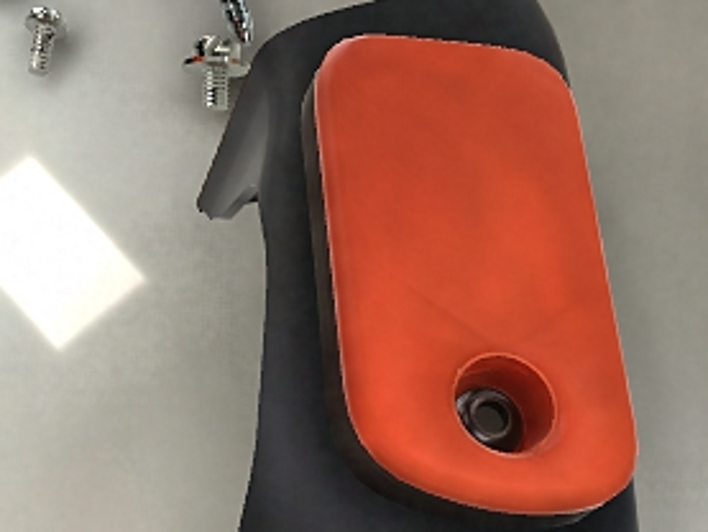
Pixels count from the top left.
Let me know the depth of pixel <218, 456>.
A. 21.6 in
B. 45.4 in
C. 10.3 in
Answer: C
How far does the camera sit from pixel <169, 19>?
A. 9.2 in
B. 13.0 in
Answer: B
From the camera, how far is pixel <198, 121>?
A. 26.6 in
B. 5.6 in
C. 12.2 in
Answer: C
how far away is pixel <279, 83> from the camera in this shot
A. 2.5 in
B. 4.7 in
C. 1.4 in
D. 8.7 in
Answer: D
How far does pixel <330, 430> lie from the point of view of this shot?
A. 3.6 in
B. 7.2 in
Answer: B
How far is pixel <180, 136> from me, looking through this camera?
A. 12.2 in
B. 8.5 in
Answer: A
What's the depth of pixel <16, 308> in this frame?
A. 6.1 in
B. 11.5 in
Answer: B
